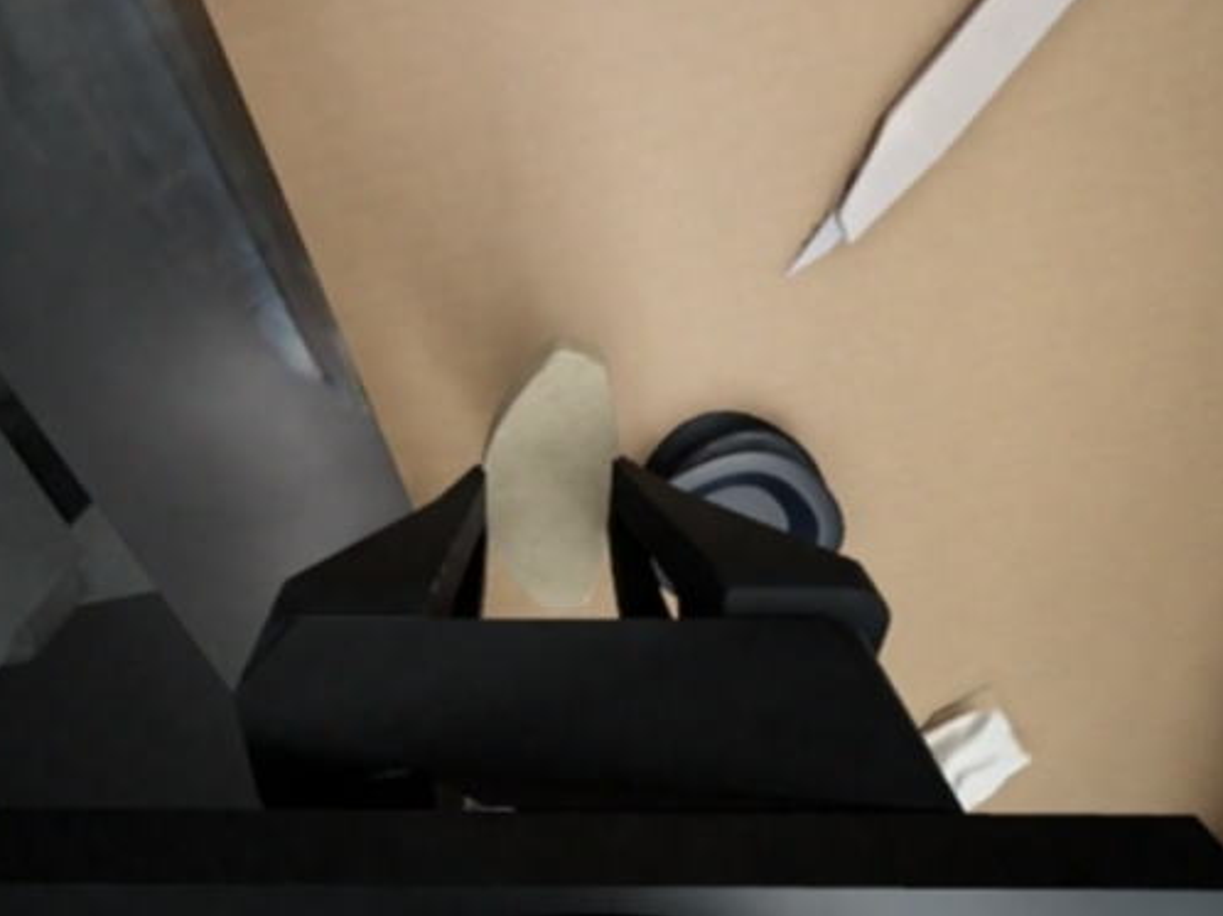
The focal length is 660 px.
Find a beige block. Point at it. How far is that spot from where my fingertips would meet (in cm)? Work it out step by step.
Where the fingertips would meet: pixel (547, 483), depth ≈ 15.7 cm
Beige block: pixel (529, 502), depth ≈ 15.0 cm
Forward = object depth - fingertip depth = 15.0 - 15.7 = -0.7 cm
Right of the fingertips ≈ -0.4 cm
Down from the fingertips ≈ 0.4 cm
Straight-line distance = √(forward² + right² + down²) = √((-0.7)² + (-0.4)² + 0.4²) = 0.9 cm
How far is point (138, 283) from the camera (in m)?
0.198
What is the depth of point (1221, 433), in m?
0.216
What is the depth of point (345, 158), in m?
0.177
